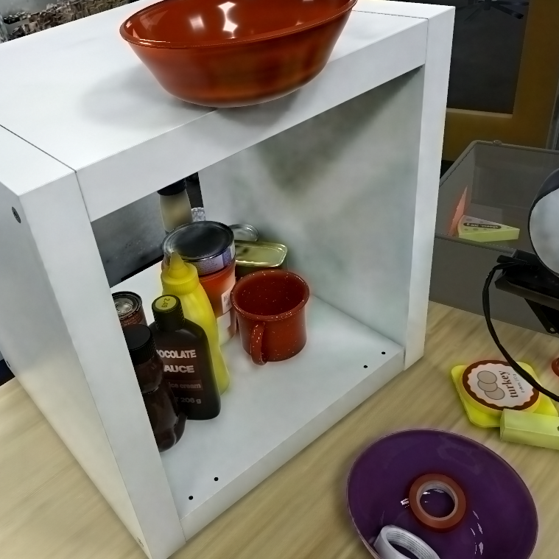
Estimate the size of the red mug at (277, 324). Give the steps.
True size ≈ 11.4 cm
Edge pixels: (262, 270), (287, 359)
Size in pixels = √((287 - 262)² + (359 - 270)²) = 92 px
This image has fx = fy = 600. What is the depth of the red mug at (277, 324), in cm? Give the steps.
Depth = focal length × true size / size in pixels = 600 × 11.4 / 92 = 74.3 cm
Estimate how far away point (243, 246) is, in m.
0.795
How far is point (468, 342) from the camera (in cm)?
75.9
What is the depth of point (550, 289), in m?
0.545
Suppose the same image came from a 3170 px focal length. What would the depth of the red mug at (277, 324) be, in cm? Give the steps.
Depth = focal length × true size / size in pixels = 3170 × 11.4 / 92 = 392.8 cm
